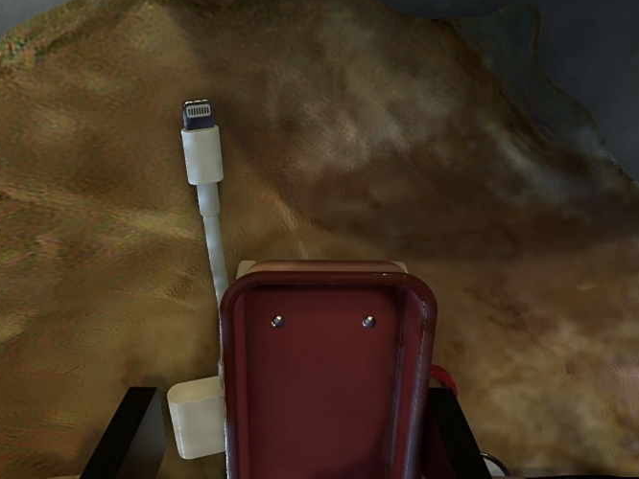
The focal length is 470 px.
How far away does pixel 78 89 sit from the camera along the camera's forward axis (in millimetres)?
98

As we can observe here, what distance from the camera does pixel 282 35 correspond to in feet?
0.325

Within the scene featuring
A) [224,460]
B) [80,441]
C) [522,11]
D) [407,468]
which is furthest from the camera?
[224,460]

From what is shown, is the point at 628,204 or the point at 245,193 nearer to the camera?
the point at 628,204

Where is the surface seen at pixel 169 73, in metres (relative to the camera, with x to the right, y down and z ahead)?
(-0.032, -0.036, 0.101)

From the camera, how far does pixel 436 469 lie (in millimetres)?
109

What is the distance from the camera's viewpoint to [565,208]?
114 mm

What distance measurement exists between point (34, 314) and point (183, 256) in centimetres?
4.2

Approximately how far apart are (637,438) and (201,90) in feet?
0.540

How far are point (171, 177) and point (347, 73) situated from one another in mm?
53

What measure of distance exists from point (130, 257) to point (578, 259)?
123 mm

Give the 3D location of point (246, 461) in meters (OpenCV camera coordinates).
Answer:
(-0.021, 0.063, 0.133)

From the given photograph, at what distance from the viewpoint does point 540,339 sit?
155 mm

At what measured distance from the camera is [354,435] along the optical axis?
14.0cm

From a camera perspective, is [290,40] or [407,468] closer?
[290,40]

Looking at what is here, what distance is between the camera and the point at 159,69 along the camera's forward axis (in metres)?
0.100

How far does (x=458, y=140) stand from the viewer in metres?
0.110
